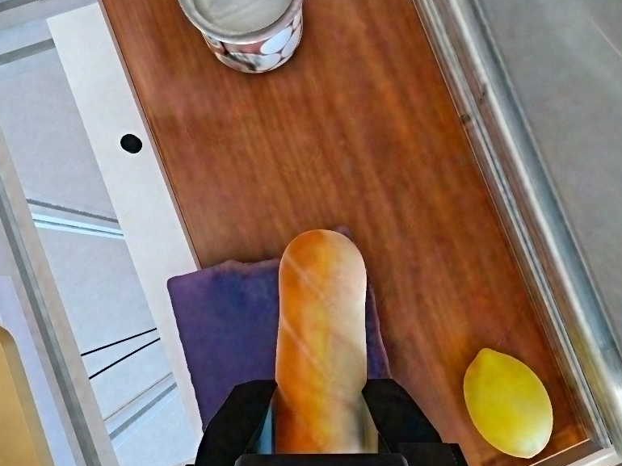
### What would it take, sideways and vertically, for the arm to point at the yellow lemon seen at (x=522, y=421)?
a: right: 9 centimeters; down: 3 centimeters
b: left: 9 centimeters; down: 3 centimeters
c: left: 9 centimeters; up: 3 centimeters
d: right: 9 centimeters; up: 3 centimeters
a

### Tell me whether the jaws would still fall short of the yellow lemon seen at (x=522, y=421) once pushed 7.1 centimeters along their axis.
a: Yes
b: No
b

